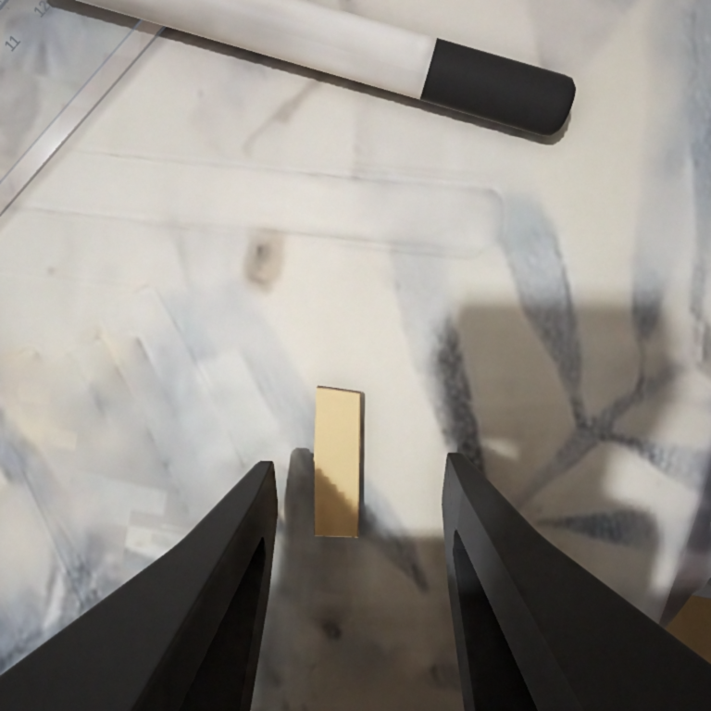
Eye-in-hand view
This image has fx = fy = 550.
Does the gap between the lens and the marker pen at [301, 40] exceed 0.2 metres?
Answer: Nope
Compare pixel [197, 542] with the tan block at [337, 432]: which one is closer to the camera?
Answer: Pixel [197, 542]
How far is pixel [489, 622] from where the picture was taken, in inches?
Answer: Roughly 4 inches
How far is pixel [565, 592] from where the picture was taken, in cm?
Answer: Roughly 6 centimetres
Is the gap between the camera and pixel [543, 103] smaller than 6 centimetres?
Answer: Nope
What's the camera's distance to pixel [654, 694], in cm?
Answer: Roughly 5 centimetres
